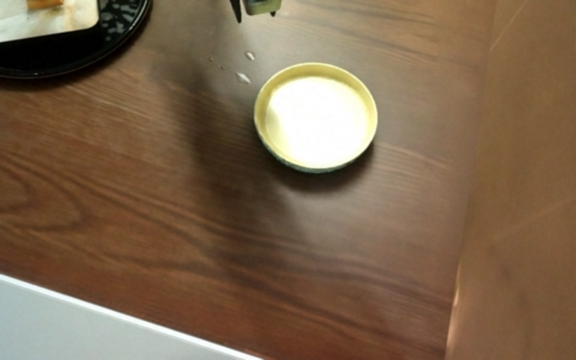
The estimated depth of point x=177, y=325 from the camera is 569 mm.
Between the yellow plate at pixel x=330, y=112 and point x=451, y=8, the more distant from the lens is point x=451, y=8.
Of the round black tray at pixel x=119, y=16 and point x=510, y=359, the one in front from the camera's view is point x=510, y=359.
